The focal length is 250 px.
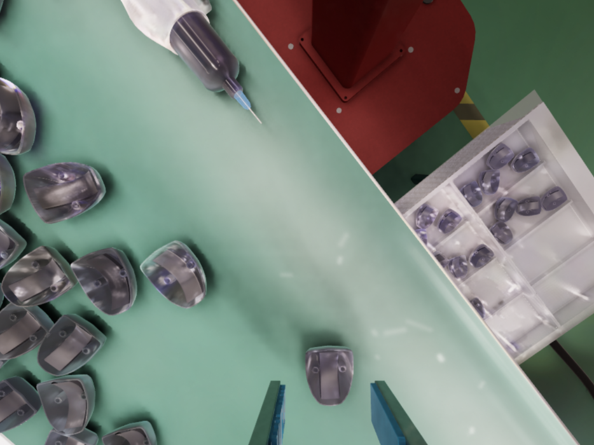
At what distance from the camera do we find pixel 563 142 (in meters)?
0.415

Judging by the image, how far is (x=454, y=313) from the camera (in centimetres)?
18.4

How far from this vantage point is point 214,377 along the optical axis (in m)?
0.199

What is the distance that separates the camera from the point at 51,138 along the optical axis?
0.593 ft

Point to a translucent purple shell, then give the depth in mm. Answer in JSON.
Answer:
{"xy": [450, 219], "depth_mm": 459}

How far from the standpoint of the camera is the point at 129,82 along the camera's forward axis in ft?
0.569

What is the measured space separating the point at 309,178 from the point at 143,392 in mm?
212

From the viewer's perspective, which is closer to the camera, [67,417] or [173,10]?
[173,10]

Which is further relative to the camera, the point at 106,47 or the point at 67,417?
the point at 67,417

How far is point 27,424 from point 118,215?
19.4 cm

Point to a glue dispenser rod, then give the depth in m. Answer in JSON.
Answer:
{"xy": [208, 60], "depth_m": 0.144}

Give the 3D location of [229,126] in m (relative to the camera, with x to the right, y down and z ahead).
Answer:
(-0.045, -0.065, 0.174)

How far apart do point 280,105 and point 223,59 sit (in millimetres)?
42

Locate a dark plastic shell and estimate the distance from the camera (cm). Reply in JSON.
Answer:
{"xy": [322, 371], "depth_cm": 18.8}

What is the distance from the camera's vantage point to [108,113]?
0.580 feet

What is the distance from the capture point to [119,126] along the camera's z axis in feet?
0.583

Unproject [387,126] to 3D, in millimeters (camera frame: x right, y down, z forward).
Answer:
(216, -228, 595)

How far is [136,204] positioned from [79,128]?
0.062 m

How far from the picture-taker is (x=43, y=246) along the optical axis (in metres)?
0.175

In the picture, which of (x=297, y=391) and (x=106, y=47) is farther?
(x=297, y=391)
